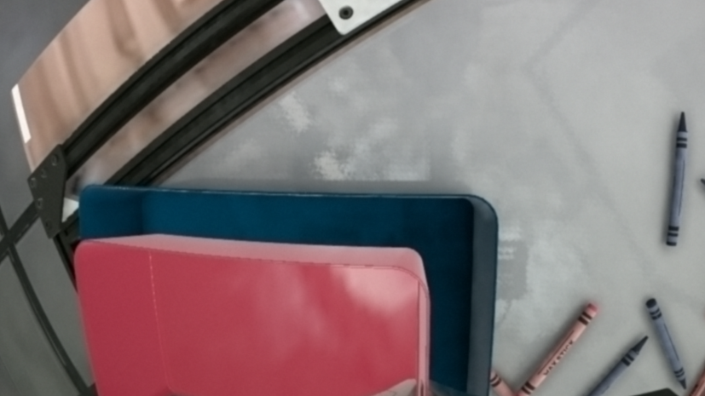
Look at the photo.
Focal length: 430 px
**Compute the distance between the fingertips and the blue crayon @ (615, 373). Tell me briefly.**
16.1 centimeters, roughly.

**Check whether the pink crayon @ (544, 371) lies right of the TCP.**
yes

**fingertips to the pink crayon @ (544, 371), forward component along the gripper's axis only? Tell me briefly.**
6.0 centimeters or so.

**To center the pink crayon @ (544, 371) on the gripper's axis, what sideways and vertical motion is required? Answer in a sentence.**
It's 8.7 centimeters right and 2.9 centimeters down.

